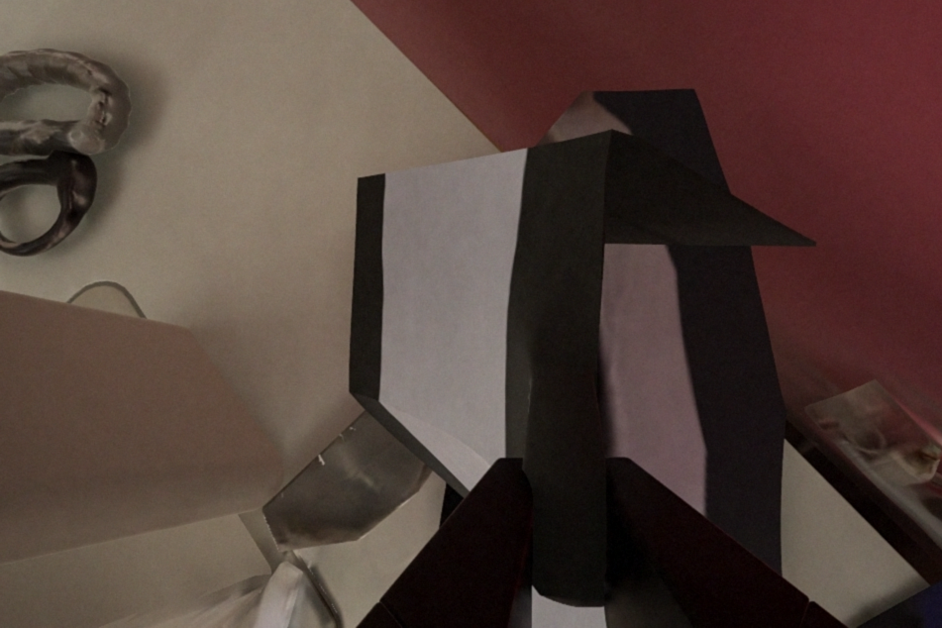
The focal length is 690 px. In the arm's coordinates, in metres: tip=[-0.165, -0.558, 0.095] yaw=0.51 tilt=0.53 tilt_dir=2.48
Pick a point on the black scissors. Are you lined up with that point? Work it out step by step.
Black scissors: pixel (89, 139)
Where the gripper would land: (613, 456)
Error right in the image ≈ -0.206 m
Error up in the image ≈ 0.119 m
Image right, in the arm's axes = (cos(yaw), sin(yaw)) = (cos(0.51), sin(0.51)) = (0.873, 0.488)
Image up, in the arm's axes = (-sin(yaw), cos(yaw)) = (-0.488, 0.873)
Move = error right × image right + error up × image up = -0.206 × (0.873, 0.488) + 0.119 × (-0.488, 0.873) = (-0.238, 0.003) m
New position = tip + move = (-0.165, -0.558) + (-0.238, 0.003) = (-0.403, -0.555) m
Length of the move = √((-0.238)² + 0.003²) = 0.238 m
Lined up (within 0.02 m)? 0.238 ≥ 0.02, so no
